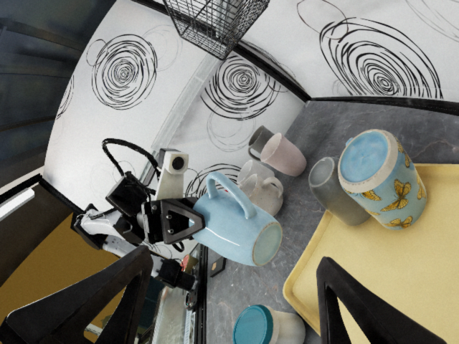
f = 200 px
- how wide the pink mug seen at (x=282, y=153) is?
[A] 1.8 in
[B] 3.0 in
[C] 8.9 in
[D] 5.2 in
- B
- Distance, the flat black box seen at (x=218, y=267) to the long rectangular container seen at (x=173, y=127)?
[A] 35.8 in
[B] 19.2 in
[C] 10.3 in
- B
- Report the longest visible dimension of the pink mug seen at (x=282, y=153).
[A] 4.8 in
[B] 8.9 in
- A
